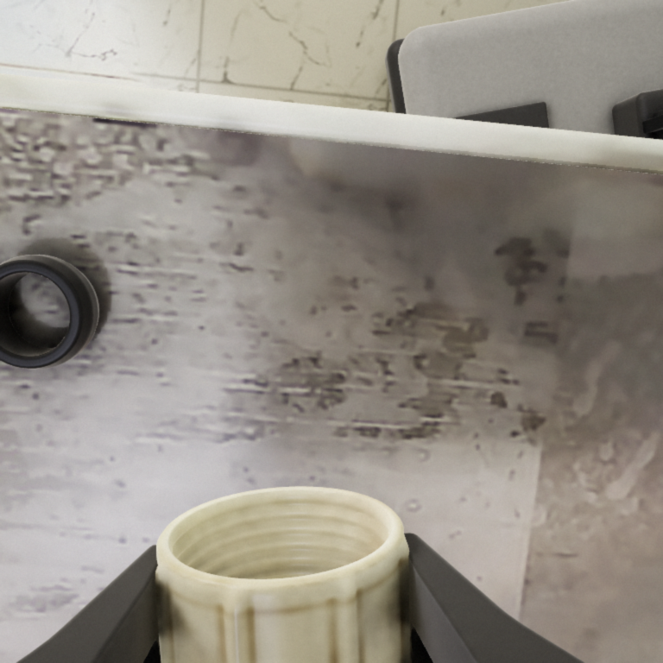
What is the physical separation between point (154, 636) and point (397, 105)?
1.039 meters

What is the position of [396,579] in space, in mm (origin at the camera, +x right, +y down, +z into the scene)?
(9, 36, 98)

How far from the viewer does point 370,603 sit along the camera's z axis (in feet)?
0.303

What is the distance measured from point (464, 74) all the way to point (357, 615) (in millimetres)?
967

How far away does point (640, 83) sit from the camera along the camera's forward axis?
96.4 cm

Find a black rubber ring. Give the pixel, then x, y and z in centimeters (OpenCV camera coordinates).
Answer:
(55, 268), at (-6.3, -1.4, 15.7)

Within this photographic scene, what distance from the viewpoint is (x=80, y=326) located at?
158 millimetres

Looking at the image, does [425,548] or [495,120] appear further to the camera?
[495,120]

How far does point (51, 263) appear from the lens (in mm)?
158

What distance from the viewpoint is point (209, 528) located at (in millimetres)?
116

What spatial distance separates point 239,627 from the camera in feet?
0.286

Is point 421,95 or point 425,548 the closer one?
point 425,548

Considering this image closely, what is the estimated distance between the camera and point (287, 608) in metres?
0.087

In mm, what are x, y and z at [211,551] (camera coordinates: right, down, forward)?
(-21, 38, 117)

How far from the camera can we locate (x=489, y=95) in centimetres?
95.8

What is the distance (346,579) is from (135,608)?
0.089 ft

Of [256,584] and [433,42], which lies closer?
[256,584]

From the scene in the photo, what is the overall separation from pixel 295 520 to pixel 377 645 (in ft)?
0.109
